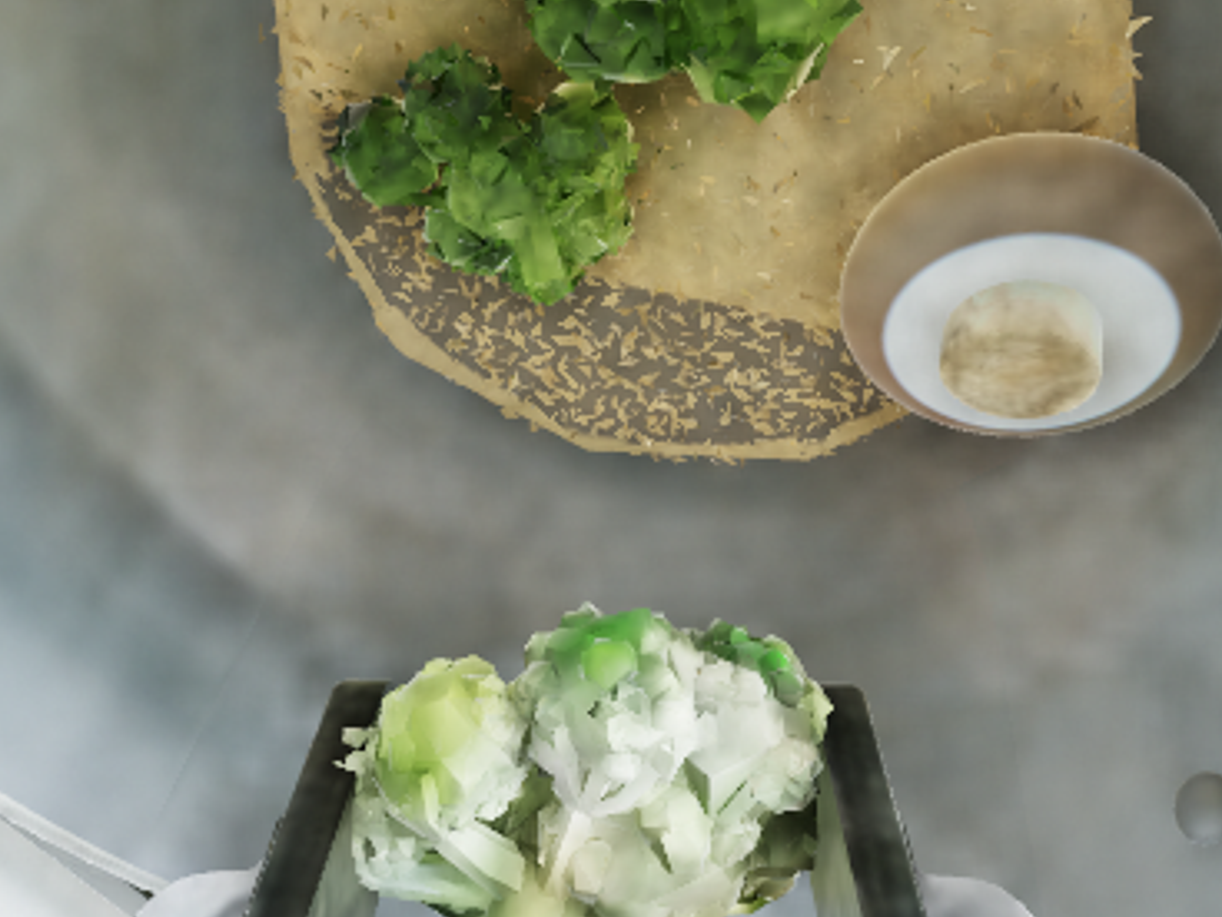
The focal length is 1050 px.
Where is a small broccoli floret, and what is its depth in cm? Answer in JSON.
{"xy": [579, 154], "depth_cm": 16.3}
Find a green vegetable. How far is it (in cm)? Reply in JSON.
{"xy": [665, 745], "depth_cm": 11.3}
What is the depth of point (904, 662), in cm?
20.3
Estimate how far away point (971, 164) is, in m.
0.152
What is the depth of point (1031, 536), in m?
0.202
